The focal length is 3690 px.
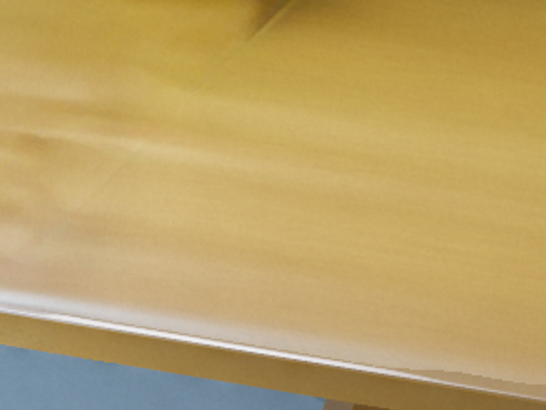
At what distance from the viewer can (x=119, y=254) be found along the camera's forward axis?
1.476 meters

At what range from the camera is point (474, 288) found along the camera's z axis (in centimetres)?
149.0

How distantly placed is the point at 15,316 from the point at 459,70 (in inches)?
8.53

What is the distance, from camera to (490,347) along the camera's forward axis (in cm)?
148.0

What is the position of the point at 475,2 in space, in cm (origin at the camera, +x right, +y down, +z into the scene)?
(8.5, -8.5, 154.6)

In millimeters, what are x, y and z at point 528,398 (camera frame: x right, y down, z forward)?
(102, 77, 1474)

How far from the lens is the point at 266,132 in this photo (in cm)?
150.8

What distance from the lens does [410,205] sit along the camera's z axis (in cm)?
150.2

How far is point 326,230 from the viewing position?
1492mm

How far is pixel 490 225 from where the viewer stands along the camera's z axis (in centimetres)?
150.3

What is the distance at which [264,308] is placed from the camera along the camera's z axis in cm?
147.4

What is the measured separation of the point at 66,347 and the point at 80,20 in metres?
0.137

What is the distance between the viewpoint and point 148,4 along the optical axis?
1525 millimetres

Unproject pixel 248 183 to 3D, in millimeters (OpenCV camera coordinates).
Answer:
(-10, -9, 1497)
